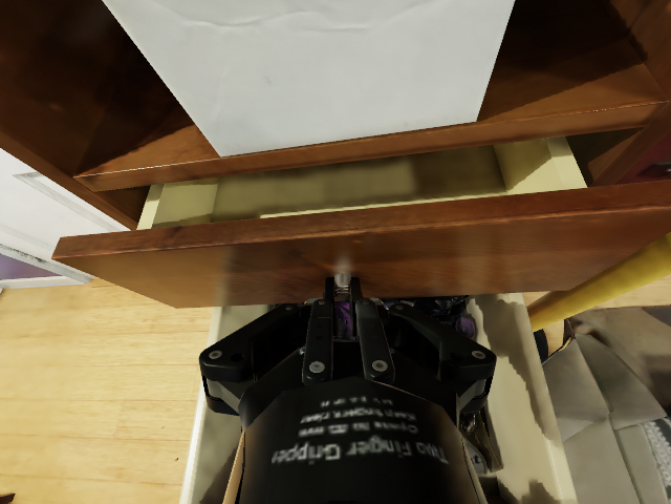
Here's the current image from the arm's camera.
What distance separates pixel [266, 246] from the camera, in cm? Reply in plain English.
The range from the camera to pixel [266, 246] is 16.8 centimeters.

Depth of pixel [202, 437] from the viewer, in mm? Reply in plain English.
Pixel [202, 437] has a depth from the camera of 263 millimeters.

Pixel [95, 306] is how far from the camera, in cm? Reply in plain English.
In camera coordinates, pixel [95, 306] has a depth of 147.7 centimeters.

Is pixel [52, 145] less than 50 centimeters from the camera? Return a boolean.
true

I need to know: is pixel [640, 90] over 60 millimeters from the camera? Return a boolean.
true

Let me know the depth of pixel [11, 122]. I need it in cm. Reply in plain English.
Pixel [11, 122] has a depth from the camera of 16.4 centimeters.

